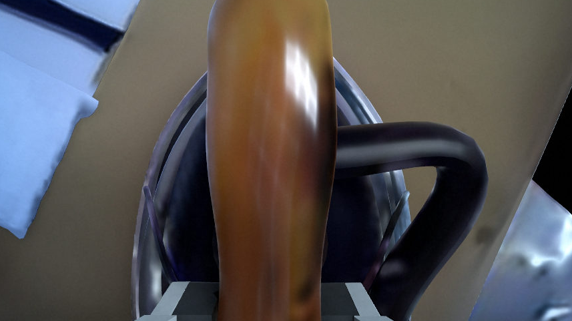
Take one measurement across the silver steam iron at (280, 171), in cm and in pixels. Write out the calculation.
Real size ≈ 14.1 cm
Edges: (165, 124), (459, 245)
Size in the image = √((459 − 165)² + (245 − 124)²) = 318 px
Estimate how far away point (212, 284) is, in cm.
8.0
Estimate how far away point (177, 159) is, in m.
0.141
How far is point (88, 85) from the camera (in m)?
0.209
